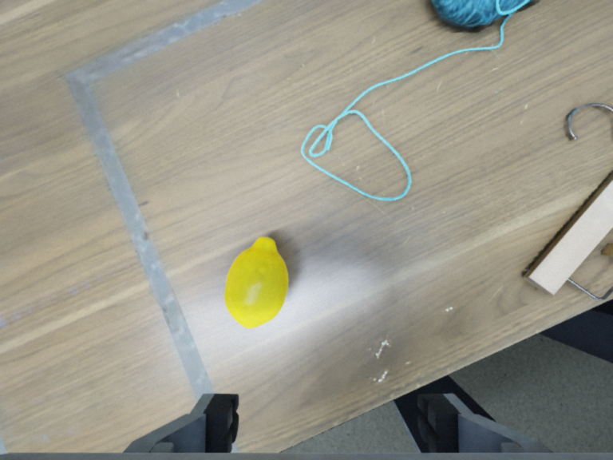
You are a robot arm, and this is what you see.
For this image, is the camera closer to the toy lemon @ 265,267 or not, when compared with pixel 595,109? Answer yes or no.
Yes.
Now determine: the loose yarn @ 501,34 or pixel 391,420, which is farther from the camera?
Pixel 391,420.
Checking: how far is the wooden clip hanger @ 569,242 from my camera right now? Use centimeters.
28.7cm.
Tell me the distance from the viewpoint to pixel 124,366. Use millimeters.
301mm.
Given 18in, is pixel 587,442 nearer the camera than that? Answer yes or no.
No.
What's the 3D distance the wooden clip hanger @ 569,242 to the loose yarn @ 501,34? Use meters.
0.234m.
